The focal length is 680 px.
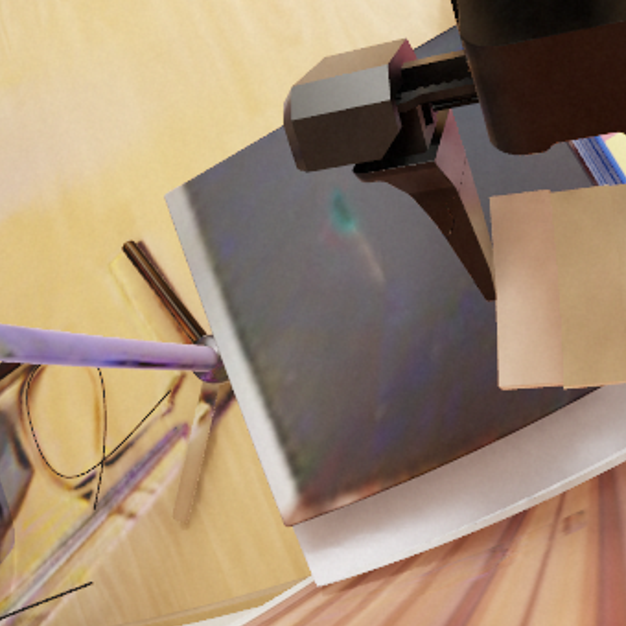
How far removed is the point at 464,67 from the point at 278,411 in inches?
10.98

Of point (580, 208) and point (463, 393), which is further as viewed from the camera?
point (463, 393)

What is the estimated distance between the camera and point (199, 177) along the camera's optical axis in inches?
18.87

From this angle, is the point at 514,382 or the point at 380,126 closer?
the point at 380,126

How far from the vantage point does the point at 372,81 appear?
20.1cm

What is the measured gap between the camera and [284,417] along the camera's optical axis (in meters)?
0.44

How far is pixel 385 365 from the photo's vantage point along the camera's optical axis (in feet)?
1.38

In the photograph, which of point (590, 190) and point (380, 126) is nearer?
point (380, 126)

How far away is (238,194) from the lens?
1.533ft

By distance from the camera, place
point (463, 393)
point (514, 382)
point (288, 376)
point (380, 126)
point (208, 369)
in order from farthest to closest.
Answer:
point (208, 369), point (288, 376), point (463, 393), point (514, 382), point (380, 126)

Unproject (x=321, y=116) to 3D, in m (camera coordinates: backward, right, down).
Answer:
(-0.206, 0.003, -0.061)

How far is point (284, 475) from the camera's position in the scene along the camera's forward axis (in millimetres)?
431

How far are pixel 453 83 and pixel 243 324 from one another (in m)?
0.28

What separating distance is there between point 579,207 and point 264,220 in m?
0.25

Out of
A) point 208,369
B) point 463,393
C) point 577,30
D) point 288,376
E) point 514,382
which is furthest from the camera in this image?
point 208,369

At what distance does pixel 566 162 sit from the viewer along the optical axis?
39.5 cm

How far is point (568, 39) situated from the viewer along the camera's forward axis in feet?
0.41

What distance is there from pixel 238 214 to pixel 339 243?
0.255 feet

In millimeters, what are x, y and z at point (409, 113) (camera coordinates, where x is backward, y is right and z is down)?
(-208, 31, -62)

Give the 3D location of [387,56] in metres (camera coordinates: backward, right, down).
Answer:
(-0.212, 0.026, -0.084)

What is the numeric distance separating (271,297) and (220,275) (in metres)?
0.04

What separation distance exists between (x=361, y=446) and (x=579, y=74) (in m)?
0.32

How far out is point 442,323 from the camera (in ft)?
1.35
